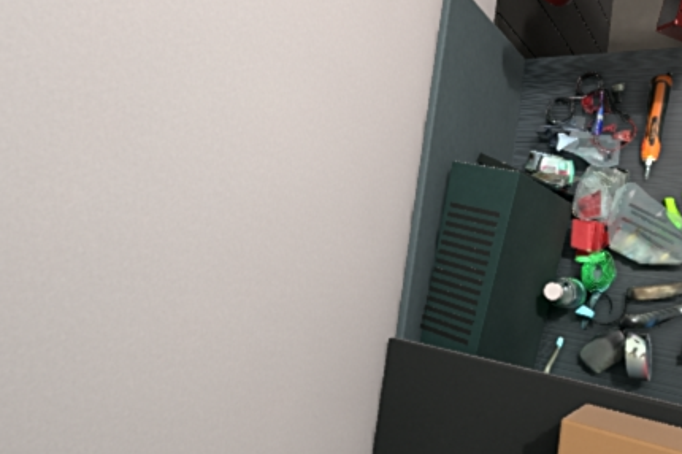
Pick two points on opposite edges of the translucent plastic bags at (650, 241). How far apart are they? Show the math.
Real size ≈ 9.5 cm
Opposite edges: (638, 261), (671, 212)
Apparent size = √((671 - 638)² + (261 - 212)²) = 59 px
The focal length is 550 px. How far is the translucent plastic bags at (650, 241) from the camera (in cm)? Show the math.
Depth = focal length · real size / apparent size = 550 · 9.5 / 59 = 88.6 cm
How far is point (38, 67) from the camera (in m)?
0.380
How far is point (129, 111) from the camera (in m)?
0.437
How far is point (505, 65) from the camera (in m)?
1.018
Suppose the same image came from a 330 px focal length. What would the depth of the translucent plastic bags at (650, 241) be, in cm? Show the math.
Depth = focal length · real size / apparent size = 330 · 9.5 / 59 = 53.1 cm
